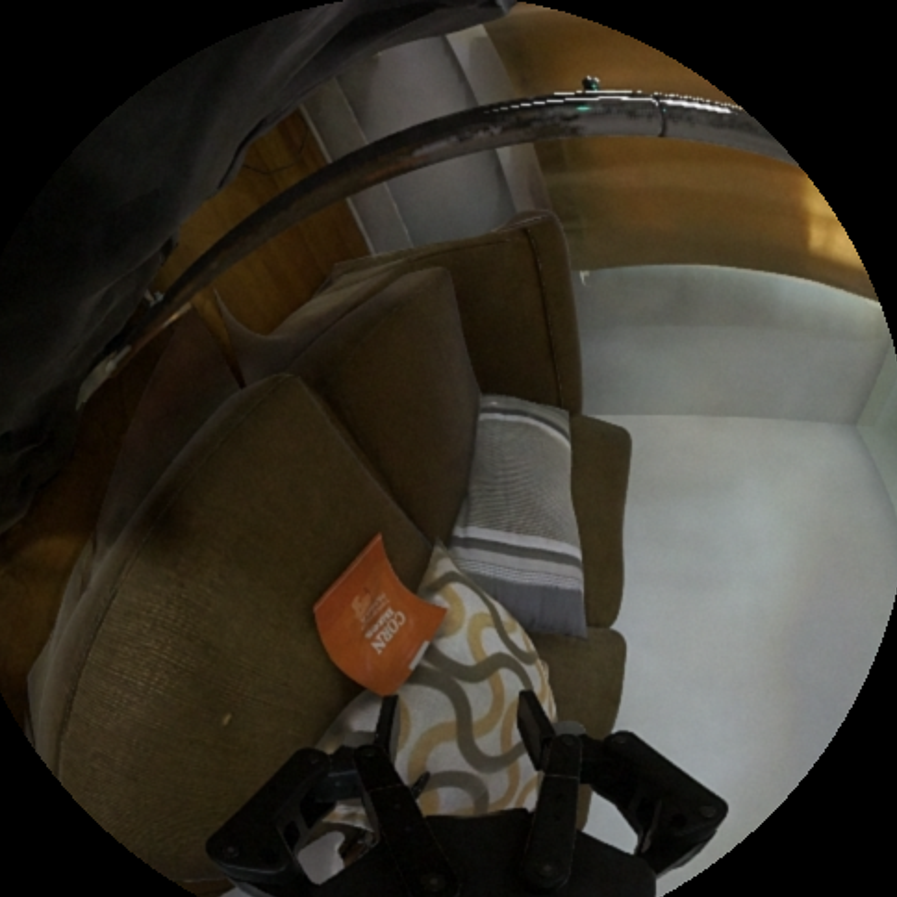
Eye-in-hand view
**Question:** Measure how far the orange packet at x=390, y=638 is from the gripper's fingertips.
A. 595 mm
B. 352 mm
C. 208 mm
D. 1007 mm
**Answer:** C. 208 mm

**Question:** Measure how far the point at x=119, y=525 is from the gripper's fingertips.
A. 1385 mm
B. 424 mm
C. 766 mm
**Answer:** B. 424 mm

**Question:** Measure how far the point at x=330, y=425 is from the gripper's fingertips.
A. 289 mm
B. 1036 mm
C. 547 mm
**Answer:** A. 289 mm

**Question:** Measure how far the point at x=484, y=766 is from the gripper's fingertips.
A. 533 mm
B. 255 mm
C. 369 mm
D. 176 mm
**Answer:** B. 255 mm

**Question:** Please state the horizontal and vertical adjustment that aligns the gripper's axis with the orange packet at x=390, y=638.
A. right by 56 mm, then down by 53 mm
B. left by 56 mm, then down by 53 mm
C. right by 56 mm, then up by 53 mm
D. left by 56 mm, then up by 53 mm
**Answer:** B. left by 56 mm, then down by 53 mm

